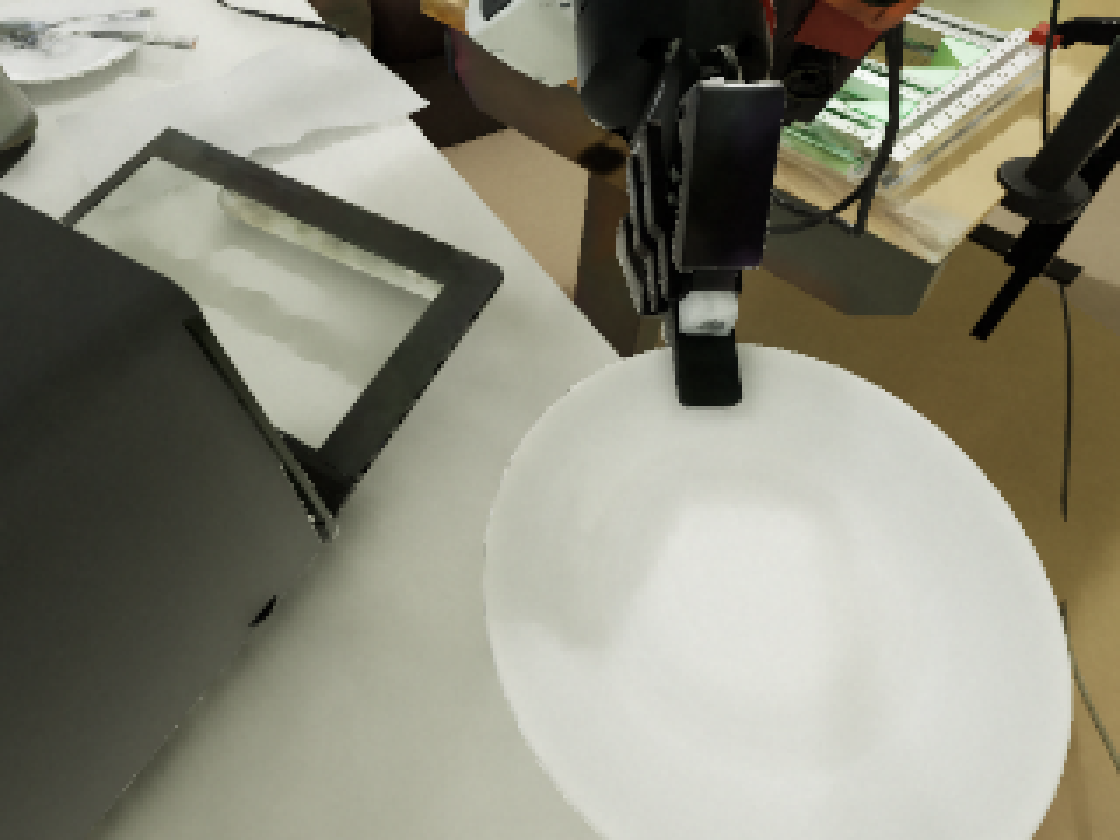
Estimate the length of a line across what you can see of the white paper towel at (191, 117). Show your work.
True size ≈ 27.4 cm
Edges: (70, 148), (384, 70)
Apparent size = √((384 − 70)² + (148 − 70)²) = 324 px
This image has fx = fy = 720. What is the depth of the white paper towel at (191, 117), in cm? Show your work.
Depth = focal length × true size ÷ apparent size = 720 × 27.4 ÷ 324 = 60.9 cm
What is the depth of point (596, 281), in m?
0.875
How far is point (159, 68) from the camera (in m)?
0.667
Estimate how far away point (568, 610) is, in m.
0.221
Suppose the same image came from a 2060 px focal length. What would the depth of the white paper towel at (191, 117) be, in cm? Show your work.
Depth = focal length × true size ÷ apparent size = 2060 × 27.4 ÷ 324 = 174.2 cm
